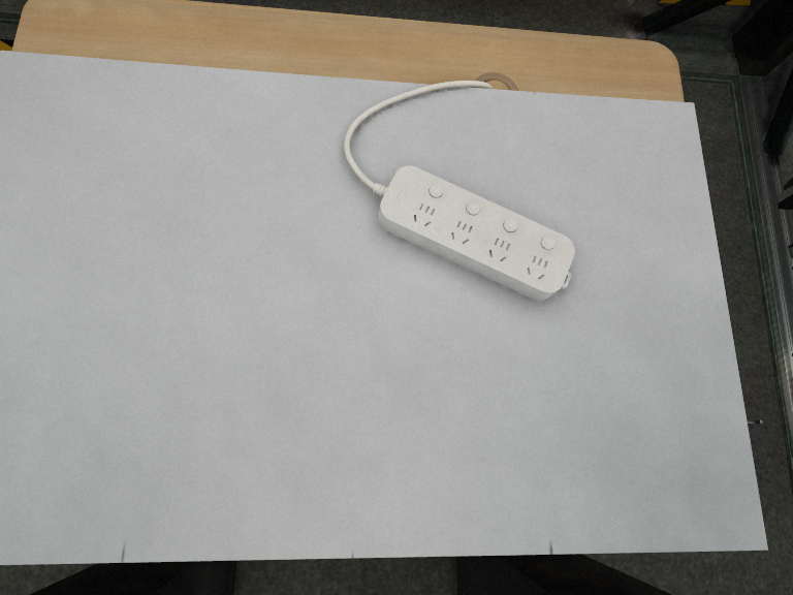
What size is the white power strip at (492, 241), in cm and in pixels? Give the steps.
Physical size ≈ 22.2 cm
Edge pixels: (375, 187), (570, 277)
Size in pixels = √((570 - 375)² + (277 - 187)²) = 215 px
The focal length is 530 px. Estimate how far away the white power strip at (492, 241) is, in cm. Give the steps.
Depth = focal length × physical size / size in pixels = 530 × 22.2 / 215 = 54.7 cm
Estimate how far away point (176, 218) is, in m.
0.547
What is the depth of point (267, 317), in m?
0.528
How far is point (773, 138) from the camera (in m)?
1.413
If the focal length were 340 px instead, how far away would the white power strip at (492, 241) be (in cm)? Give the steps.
Depth = focal length × physical size / size in pixels = 340 × 22.2 / 215 = 35.1 cm
